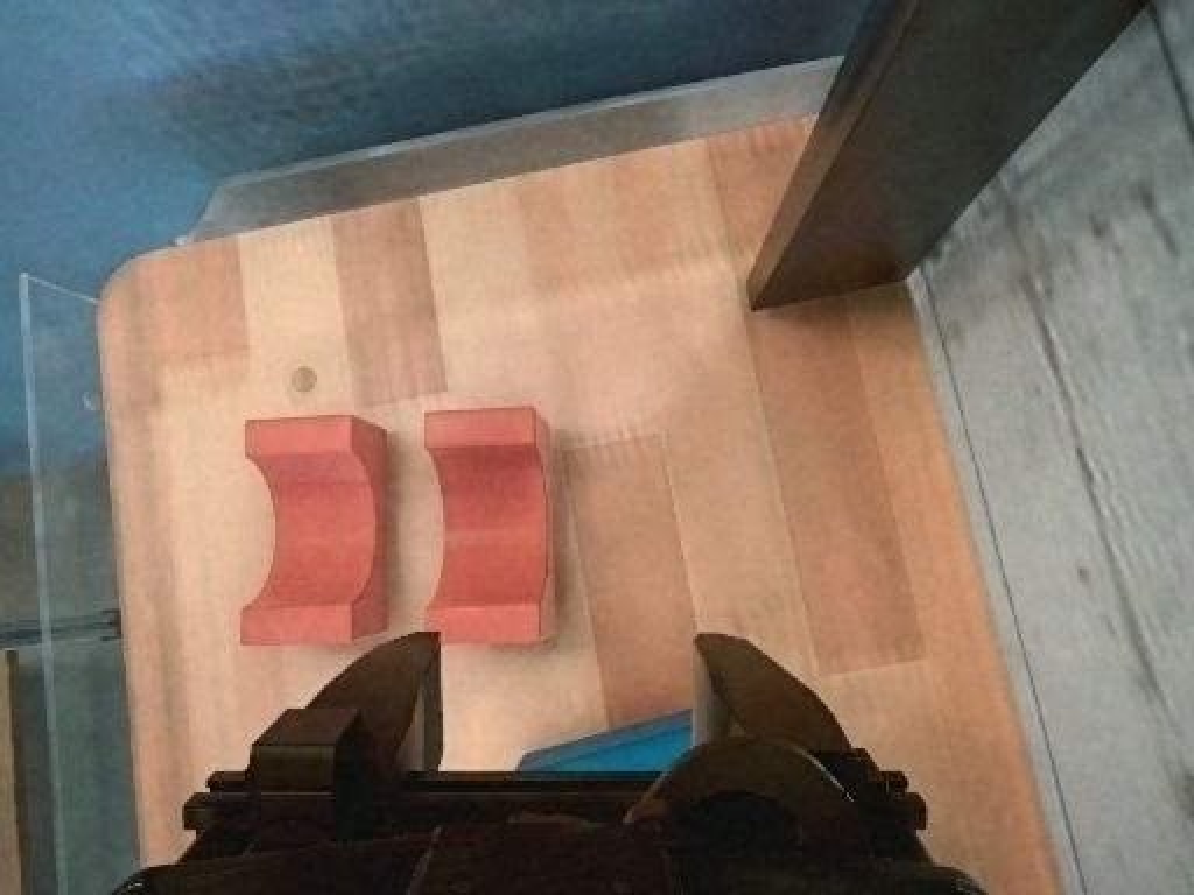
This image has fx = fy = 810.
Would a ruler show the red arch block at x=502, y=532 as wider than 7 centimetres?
No
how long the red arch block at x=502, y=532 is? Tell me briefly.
About 5.9 centimetres, I think.
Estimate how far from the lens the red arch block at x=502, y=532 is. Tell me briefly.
Depth: 22.3 centimetres.
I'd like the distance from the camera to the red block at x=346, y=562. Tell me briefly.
22.4 centimetres from the camera.
